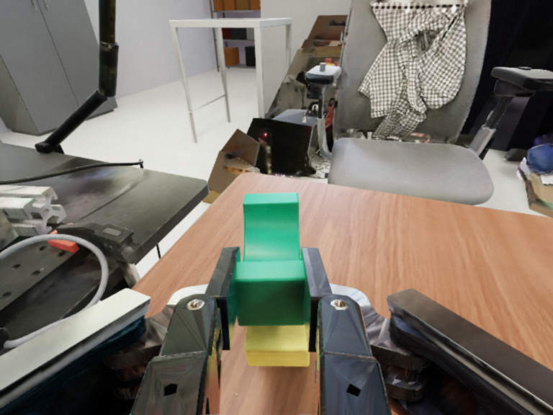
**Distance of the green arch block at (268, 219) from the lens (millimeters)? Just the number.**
149

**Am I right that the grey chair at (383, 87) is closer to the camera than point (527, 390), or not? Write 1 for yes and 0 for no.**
0

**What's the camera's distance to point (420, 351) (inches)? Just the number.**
2.7

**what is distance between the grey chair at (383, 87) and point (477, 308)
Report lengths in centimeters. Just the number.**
103.5

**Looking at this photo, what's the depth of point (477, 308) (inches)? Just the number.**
7.6

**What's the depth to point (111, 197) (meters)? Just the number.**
0.382

